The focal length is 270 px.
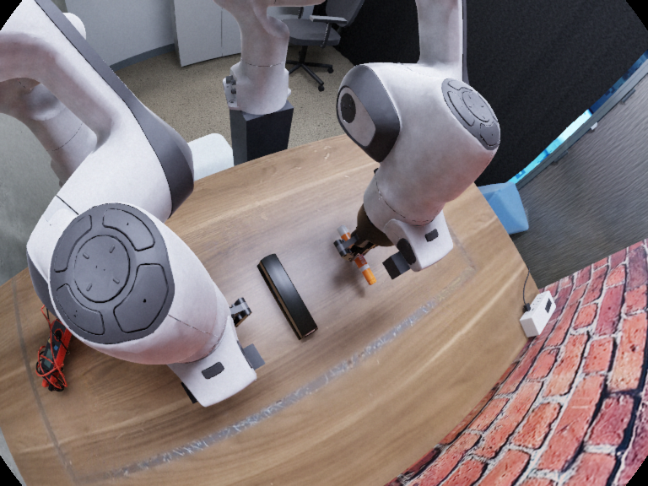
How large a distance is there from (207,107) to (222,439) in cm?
205.5

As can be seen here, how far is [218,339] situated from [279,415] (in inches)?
10.60

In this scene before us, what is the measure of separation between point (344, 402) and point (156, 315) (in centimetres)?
41.0

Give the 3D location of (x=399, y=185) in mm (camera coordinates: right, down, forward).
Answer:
(74, -57, 250)

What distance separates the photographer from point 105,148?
14.4 cm

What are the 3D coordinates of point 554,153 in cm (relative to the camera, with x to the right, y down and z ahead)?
(144.0, -55.5, 115.9)

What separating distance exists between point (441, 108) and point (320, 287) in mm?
375

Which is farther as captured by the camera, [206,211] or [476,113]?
[206,211]

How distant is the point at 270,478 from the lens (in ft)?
1.067

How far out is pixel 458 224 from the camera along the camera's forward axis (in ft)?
2.034

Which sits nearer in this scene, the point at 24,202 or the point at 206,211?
the point at 206,211

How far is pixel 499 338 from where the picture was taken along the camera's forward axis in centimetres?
52.0

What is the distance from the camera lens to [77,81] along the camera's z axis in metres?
0.099

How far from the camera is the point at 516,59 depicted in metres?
1.063

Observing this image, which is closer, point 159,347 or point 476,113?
point 159,347

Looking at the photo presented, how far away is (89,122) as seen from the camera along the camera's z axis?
13.7 centimetres

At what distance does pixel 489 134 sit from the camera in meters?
0.173
